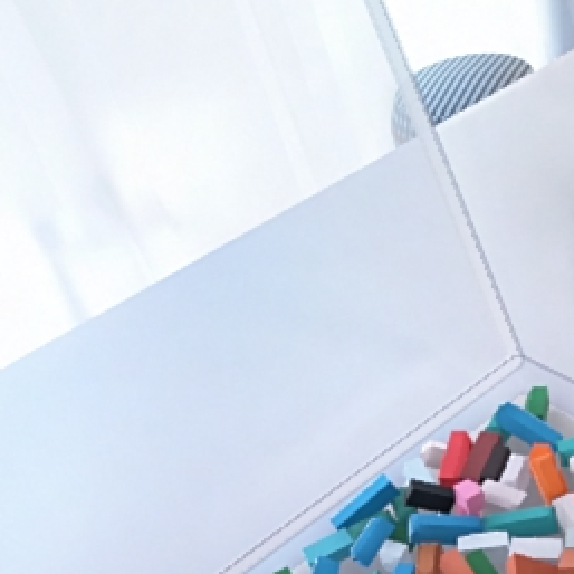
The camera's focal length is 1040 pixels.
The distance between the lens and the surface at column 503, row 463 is 12 in.
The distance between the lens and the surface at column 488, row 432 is 13 in.
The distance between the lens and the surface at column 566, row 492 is 11 in.
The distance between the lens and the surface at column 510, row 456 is 12 in.
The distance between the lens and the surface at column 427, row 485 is 12 in.
